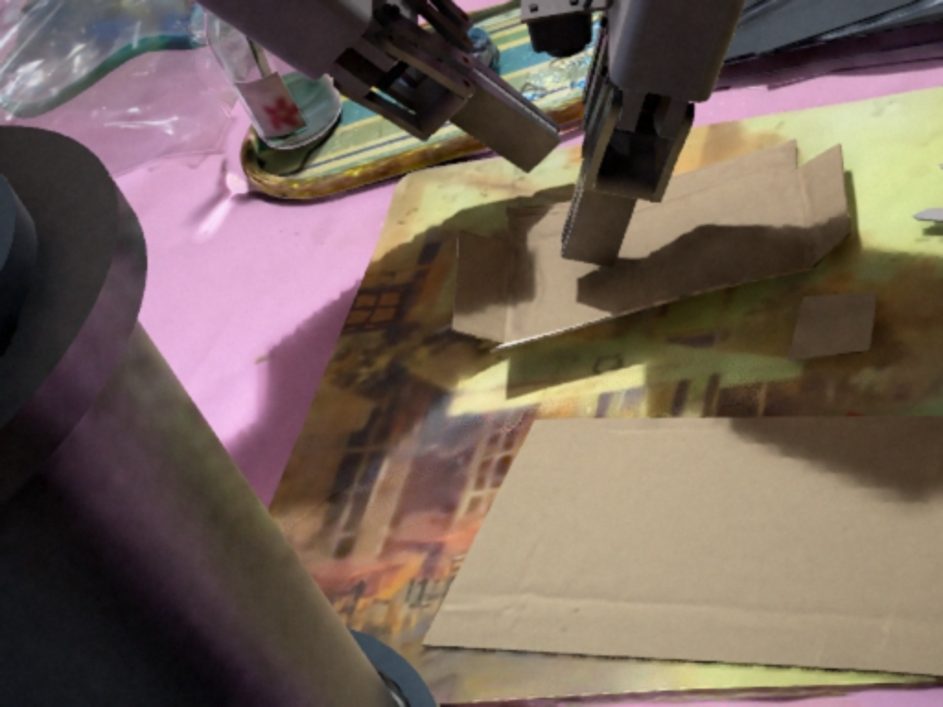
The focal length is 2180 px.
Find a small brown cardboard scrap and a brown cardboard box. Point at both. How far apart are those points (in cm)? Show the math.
Small brown cardboard scrap: at (833, 326), depth ≈ 86.7 cm
Brown cardboard box: at (746, 220), depth ≈ 93.2 cm
Offset across the image ≈ 5.3 cm
Depth offset = 93.2 - 86.7 = 6.5 cm
Straight-line distance = √(offset across the image² + depth offset²) = √(5.3² + 6.5²) = 8.4 cm
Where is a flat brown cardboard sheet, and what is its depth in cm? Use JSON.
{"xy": [713, 551], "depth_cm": 80.6}
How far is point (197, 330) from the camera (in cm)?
105.3
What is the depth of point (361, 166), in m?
1.079
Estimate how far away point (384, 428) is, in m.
0.938
